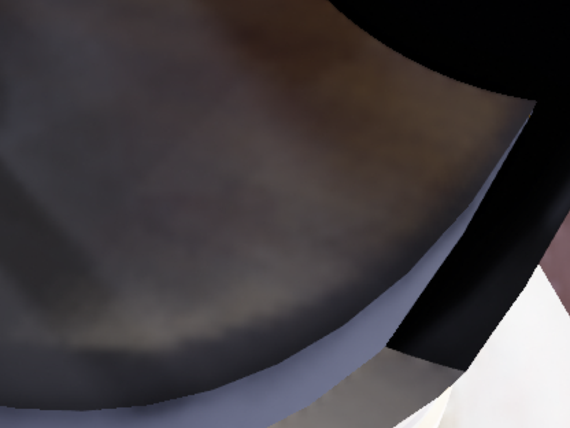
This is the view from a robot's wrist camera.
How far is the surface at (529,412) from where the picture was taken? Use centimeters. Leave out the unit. 10.8
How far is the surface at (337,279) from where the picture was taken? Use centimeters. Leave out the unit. 2.1
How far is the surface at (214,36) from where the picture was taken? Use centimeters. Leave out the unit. 1.9
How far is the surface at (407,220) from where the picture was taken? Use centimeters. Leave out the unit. 1.9
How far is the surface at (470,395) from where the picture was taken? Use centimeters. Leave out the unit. 10.9
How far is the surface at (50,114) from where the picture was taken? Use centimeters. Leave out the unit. 2.1
